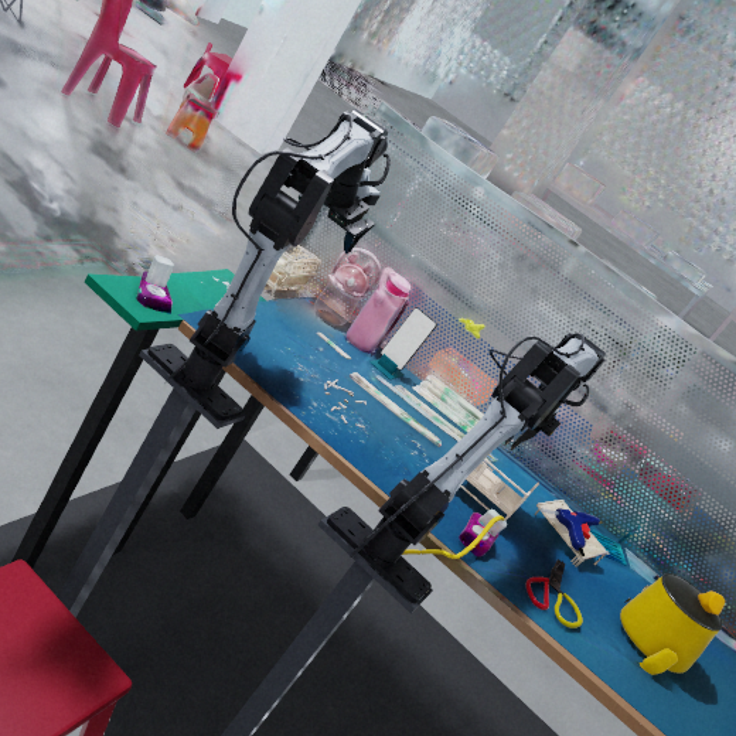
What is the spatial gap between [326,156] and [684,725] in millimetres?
1186

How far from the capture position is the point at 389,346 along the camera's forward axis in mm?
2059

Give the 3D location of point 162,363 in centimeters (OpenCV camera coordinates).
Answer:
(-37.4, -0.9, 148.3)

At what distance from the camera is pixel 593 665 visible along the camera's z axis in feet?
4.89

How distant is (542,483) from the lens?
2036 mm

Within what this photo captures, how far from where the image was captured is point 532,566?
1.66 m

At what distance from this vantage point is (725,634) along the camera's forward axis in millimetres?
1900

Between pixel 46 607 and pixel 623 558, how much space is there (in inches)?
49.81

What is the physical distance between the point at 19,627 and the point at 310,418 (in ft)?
2.13

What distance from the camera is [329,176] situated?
4.211ft

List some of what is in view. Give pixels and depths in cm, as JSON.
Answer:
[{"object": "pink bunny cup", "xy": [347, 283], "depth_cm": 204.7}, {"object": "blue glue gun", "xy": [583, 520], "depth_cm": 182.7}, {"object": "pink water bottle", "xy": [368, 324], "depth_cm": 205.9}, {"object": "phone", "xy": [415, 324], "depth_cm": 203.9}, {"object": "yellow appliance", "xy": [663, 637], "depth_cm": 158.9}]

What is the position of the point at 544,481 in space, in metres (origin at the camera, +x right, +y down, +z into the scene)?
(0.436, 0.282, 2.048)

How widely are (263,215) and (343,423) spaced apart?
1.819 ft

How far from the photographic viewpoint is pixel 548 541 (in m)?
1.79

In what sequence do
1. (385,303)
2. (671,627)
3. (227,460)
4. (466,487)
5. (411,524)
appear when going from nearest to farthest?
(411,524) → (671,627) → (466,487) → (385,303) → (227,460)

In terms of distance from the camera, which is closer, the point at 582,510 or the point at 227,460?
the point at 582,510

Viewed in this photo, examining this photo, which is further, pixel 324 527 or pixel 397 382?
pixel 397 382

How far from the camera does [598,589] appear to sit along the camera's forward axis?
174.0cm
